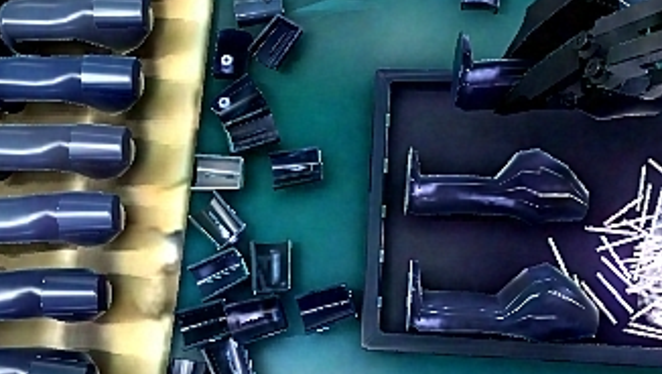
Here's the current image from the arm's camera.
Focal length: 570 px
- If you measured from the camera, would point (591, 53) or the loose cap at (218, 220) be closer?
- point (591, 53)
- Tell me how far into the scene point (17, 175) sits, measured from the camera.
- 33.7 cm
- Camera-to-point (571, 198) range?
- 27.8 cm
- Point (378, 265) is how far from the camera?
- 29.0 cm
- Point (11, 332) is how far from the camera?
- 30.5 cm
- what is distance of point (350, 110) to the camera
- 33.5 cm
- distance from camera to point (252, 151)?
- 33.2 cm
